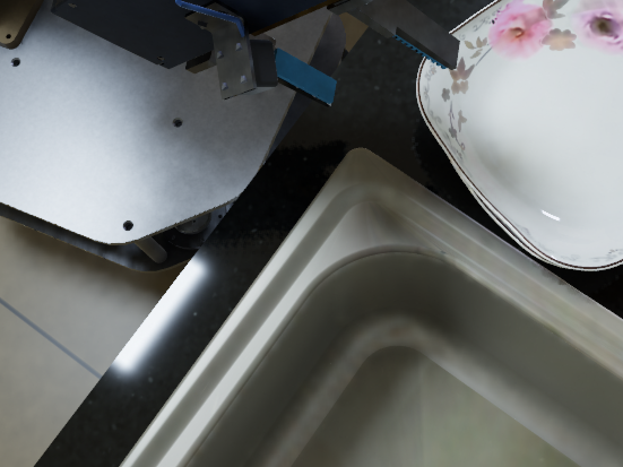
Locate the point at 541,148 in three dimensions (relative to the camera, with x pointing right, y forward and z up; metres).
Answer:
(0.148, 0.548, 0.055)

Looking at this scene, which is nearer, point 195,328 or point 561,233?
point 561,233

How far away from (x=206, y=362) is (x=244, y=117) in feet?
1.762

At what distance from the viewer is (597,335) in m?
0.532

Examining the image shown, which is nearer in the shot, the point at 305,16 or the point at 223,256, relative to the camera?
the point at 223,256

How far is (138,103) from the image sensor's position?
3.452ft

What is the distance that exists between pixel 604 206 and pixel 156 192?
60.7cm

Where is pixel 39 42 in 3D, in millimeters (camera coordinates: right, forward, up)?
(-344, 1088, 241)

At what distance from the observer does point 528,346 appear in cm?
59.9

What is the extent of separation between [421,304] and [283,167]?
0.177 meters

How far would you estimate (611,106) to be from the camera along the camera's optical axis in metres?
0.551

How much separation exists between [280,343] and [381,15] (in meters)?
0.240

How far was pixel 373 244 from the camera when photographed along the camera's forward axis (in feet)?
1.854

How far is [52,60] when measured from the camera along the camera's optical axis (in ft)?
3.541

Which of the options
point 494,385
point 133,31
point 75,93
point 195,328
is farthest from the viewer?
point 75,93

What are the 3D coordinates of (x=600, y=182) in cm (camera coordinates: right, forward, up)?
(18.4, 54.0, 3.2)

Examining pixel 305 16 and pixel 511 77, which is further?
pixel 305 16

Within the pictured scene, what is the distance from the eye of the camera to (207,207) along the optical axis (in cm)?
100.7

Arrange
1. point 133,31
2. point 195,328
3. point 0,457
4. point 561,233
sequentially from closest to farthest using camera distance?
point 133,31 < point 561,233 < point 195,328 < point 0,457

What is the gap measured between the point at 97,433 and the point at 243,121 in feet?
1.832

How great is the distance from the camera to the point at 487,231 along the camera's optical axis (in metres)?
0.553

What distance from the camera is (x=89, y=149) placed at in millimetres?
1041

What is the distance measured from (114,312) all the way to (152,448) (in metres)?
0.887
